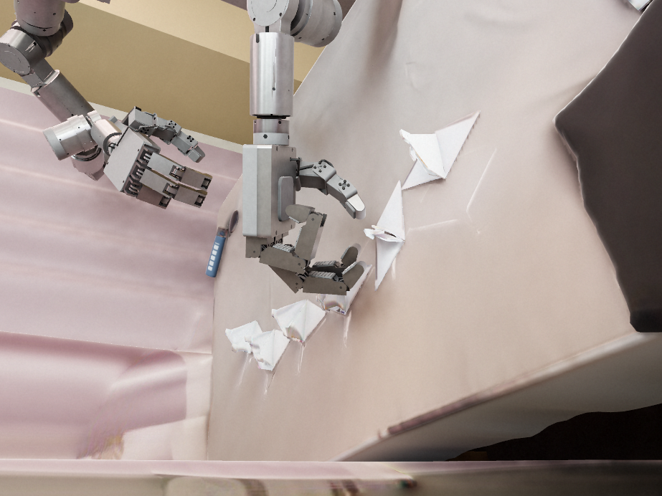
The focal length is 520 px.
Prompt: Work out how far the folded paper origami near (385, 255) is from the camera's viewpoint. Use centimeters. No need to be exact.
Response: 66 cm

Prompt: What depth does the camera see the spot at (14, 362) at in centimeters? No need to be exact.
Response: 97 cm

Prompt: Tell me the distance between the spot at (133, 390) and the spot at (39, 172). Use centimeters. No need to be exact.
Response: 65 cm

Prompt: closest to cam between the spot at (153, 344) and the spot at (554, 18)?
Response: the spot at (554, 18)

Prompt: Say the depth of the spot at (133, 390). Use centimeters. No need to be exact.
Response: 106 cm

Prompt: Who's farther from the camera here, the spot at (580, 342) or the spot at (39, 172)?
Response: the spot at (39, 172)

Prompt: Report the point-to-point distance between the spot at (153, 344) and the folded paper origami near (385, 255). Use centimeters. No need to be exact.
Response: 80 cm

